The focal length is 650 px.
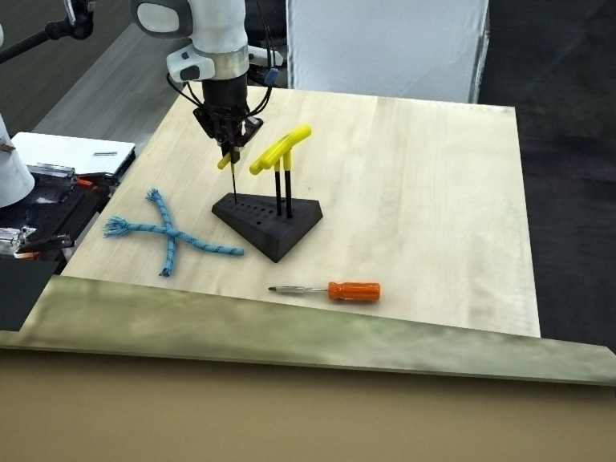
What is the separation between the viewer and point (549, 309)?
86.77 inches

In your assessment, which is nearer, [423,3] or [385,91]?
[423,3]

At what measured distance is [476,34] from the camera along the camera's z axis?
8.620ft

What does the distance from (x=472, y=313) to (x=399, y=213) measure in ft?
0.897

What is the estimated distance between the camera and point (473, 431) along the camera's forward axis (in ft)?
1.783

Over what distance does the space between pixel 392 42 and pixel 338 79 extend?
295mm

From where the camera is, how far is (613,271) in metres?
2.335

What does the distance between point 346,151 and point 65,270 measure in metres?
0.630

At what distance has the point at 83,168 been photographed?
5.262 feet

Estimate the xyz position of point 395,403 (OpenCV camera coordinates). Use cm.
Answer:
(7.6, 15.0, 56.3)

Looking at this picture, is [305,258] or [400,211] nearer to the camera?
[305,258]

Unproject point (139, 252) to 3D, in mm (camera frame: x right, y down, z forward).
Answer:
(-309, 39, 1188)

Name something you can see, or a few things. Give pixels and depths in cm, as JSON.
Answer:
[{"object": "orange screwdriver", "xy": [355, 291], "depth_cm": 106.8}, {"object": "large yellow hex key", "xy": [294, 139], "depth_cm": 108.4}, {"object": "black stand", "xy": [273, 237], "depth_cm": 114.5}, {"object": "blue rope", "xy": [121, 228], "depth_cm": 121.5}]

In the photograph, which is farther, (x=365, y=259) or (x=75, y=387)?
(x=365, y=259)

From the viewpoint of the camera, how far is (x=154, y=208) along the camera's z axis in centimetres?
128.2

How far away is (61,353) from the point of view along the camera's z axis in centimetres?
60.6

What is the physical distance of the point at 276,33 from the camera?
9.445ft

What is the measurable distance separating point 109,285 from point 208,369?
0.496ft
